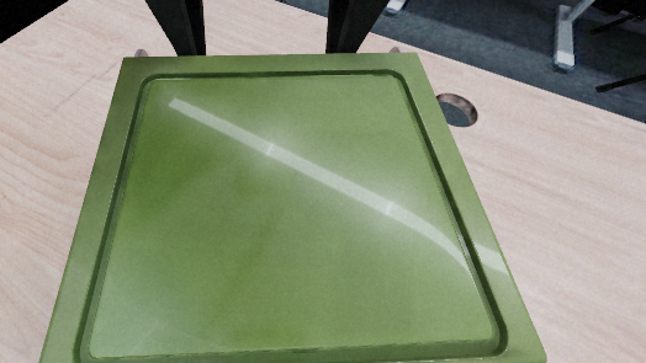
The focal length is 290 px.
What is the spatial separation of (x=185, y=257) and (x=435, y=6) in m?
1.83

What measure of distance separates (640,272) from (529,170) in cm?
10.6

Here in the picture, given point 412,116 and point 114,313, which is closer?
point 114,313

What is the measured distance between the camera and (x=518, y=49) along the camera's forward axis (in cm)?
146.8

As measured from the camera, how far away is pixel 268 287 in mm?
88

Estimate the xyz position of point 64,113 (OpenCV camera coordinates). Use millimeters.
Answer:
(-287, -74, 257)

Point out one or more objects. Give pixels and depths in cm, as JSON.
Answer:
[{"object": "green storage box", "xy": [297, 198], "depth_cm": 10.1}]

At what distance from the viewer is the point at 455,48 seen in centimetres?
140.5

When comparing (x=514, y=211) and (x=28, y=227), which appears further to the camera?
(x=514, y=211)

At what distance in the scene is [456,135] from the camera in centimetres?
34.5

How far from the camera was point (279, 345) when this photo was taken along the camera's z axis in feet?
0.27

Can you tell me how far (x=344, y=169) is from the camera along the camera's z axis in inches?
4.33

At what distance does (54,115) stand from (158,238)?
31.0cm

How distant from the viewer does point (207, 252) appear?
0.09 m

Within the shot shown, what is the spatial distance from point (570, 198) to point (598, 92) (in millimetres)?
1431

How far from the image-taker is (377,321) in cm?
9.2

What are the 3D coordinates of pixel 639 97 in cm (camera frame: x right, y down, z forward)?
(122.8, -36.5, 143.6)
